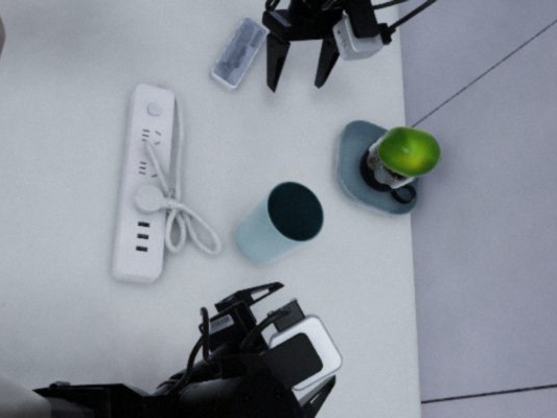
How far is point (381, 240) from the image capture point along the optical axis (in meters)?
0.818

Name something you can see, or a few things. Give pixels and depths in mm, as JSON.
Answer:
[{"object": "green mango", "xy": [396, 149], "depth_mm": 760}, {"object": "white power strip", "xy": [140, 221], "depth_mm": 635}, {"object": "light blue cup", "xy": [282, 222], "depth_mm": 720}]

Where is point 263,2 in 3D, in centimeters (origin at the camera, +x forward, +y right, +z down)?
(88.2, -2.2, -31.0)

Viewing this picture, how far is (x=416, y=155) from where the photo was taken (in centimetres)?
75.9

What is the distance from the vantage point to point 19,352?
0.562 meters

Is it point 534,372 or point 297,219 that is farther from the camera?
point 297,219

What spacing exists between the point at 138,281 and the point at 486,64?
527 mm

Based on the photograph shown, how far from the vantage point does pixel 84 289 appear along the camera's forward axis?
24.05 inches

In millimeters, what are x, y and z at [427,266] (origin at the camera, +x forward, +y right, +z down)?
(799, 201, 78)

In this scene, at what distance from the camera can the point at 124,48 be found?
74.1cm

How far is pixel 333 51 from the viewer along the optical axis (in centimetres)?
72.2

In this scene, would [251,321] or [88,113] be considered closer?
[251,321]

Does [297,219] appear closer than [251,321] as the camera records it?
No

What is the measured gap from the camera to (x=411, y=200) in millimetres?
816

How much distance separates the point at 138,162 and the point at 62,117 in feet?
0.346

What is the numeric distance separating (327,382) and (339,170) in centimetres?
34.0

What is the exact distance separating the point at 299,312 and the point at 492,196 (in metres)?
0.401

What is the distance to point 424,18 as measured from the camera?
941mm
